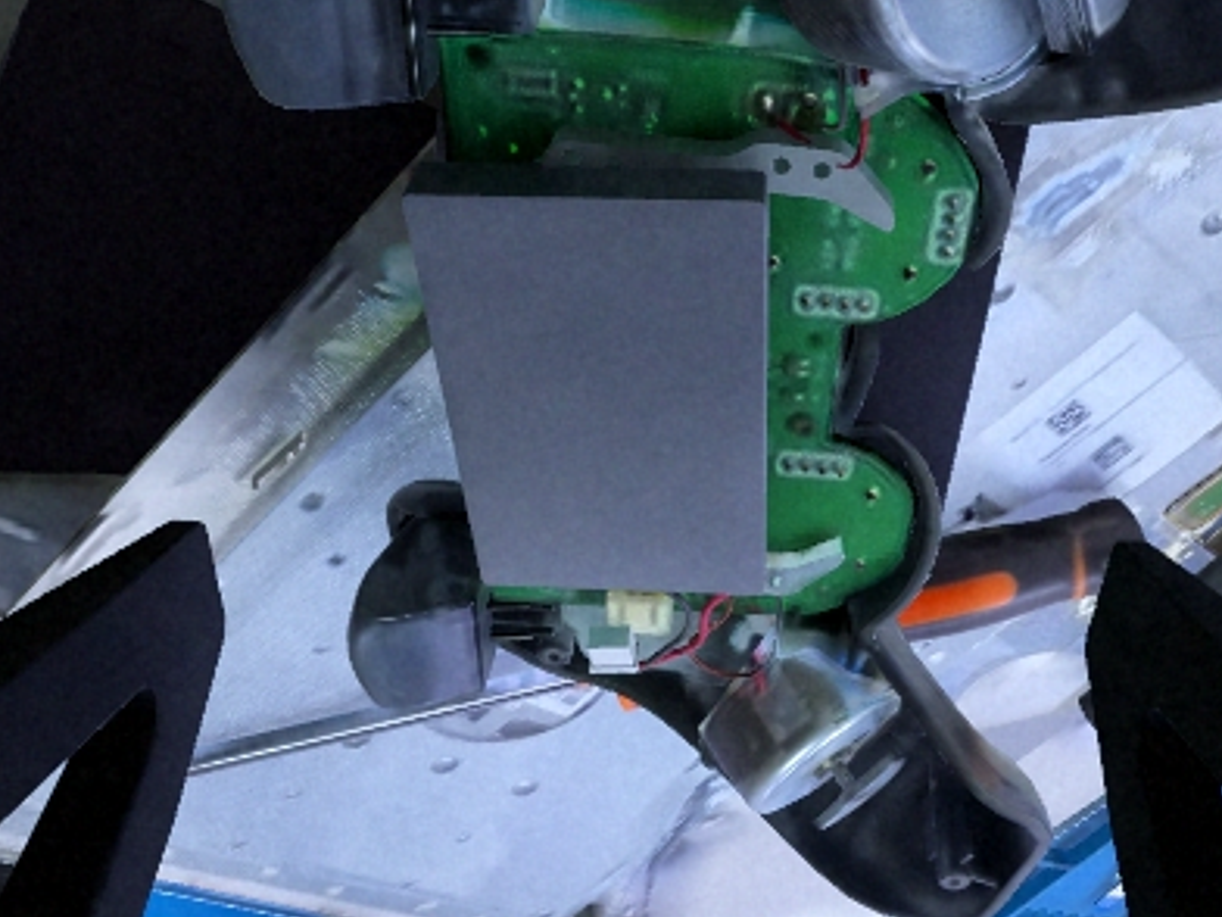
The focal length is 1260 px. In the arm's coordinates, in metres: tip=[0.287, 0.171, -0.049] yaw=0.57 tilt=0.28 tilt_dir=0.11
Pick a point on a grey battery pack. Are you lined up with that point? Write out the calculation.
Grey battery pack: pixel (575, 391)
Spot straight below the gripper: (618, 414)
Offset right in the picture ≈ -0.004 m
Offset up in the picture ≈ 0.003 m
Picture right, in the arm's axes = (cos(yaw), sin(yaw)) = (cos(0.57), sin(0.57)) = (0.842, 0.540)
Picture up, in the arm's axes = (-sin(yaw), cos(yaw)) = (-0.540, 0.842)
Move = offset right × picture right + offset up × picture up = -0.004 × (0.842, 0.540) + 0.003 × (-0.540, 0.842) = (-0.005, 0.000) m
New position = tip + move = (0.287, 0.171) + (-0.005, 0.000) = (0.282, 0.171) m
Length of the move = √((-0.005)² + 0.000²) = 0.005 m
Lined up (within 0.02 m)? 0.005 < 0.02, so yes
